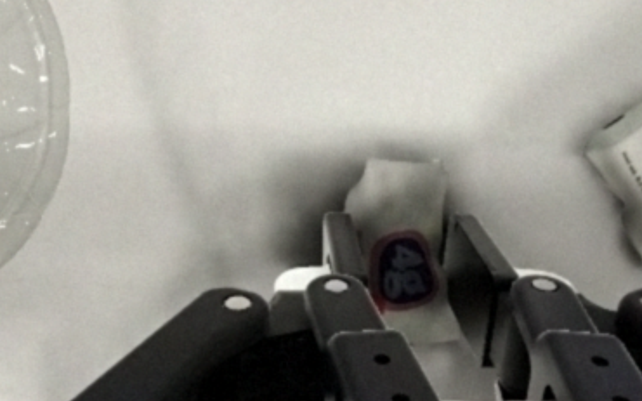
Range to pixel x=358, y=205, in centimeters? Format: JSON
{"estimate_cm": 16.1}

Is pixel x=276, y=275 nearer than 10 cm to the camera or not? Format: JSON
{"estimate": false}

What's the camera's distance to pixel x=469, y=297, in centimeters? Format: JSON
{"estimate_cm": 15.0}

